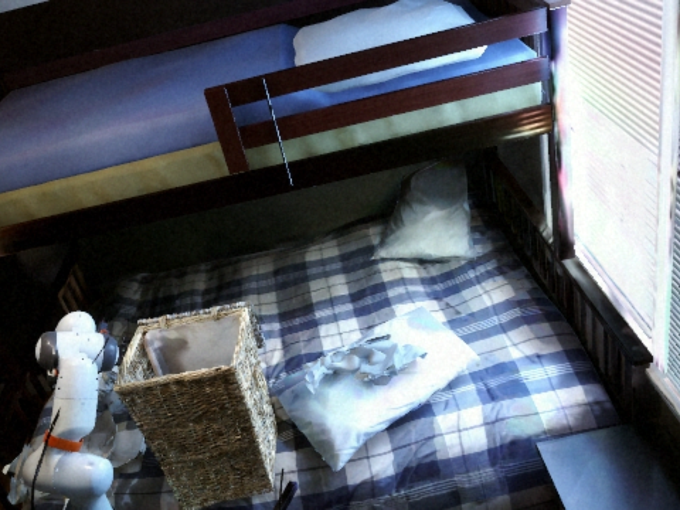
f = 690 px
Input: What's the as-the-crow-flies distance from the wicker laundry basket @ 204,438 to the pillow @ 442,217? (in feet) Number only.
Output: 5.0
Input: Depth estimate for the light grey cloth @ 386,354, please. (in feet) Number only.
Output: 7.5
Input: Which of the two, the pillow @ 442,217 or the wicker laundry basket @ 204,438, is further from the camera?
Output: pillow
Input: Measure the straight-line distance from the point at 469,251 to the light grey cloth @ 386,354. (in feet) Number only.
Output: 2.8
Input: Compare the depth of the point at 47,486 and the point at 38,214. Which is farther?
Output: point at 38,214
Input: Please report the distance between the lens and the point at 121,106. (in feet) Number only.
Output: 7.8
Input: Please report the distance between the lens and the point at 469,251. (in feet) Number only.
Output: 9.7
